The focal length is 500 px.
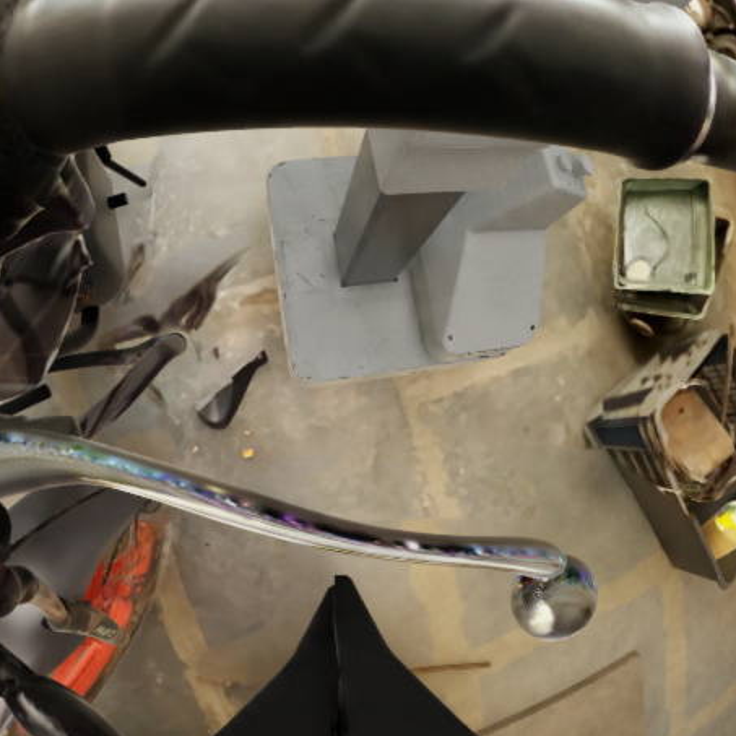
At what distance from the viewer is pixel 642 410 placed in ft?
3.874

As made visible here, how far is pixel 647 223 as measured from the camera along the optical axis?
135.4cm

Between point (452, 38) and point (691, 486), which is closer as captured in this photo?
point (452, 38)

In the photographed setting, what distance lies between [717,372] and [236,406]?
1.419m

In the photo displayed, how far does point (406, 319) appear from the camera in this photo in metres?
1.054

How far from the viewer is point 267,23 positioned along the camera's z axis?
0.062 meters

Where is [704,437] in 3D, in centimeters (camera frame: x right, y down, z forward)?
(96.2, 19.1, 121.0)

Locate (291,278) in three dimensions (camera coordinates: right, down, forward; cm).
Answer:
(-15.6, -18.5, 102.2)

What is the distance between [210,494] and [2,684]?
0.347 metres

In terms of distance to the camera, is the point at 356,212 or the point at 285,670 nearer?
the point at 285,670

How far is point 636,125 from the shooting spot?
7.6 cm

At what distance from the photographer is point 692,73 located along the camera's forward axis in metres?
0.067

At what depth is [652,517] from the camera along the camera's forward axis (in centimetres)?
133.1

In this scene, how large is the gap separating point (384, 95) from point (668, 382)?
4.579 ft

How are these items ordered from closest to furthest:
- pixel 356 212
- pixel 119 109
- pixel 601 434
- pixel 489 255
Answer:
pixel 119 109
pixel 356 212
pixel 489 255
pixel 601 434

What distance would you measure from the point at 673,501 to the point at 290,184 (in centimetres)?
127.4

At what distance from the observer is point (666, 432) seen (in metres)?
1.168
